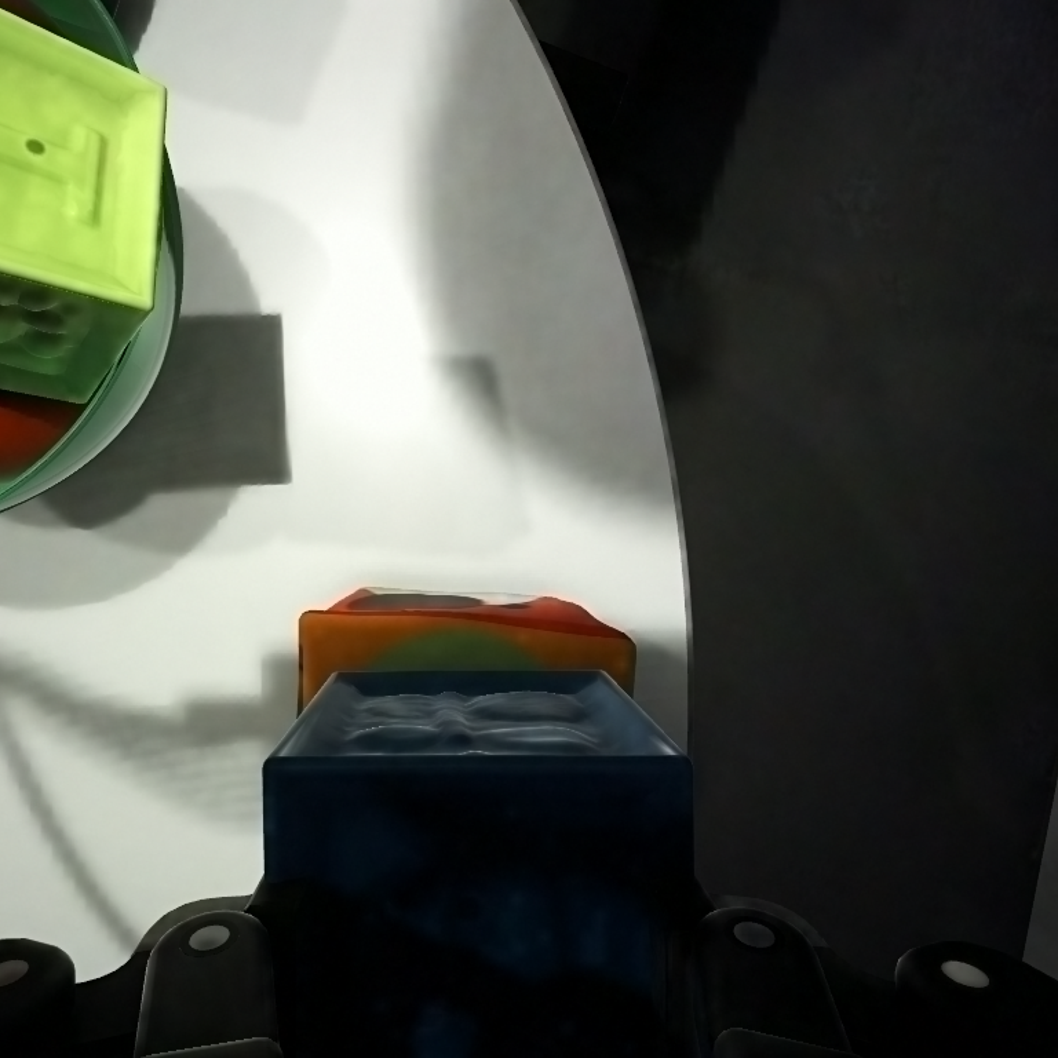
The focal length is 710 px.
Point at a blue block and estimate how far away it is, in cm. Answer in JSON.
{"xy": [456, 852], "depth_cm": 9.2}
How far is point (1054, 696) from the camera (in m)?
1.002
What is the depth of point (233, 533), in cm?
24.3
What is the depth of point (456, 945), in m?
0.093
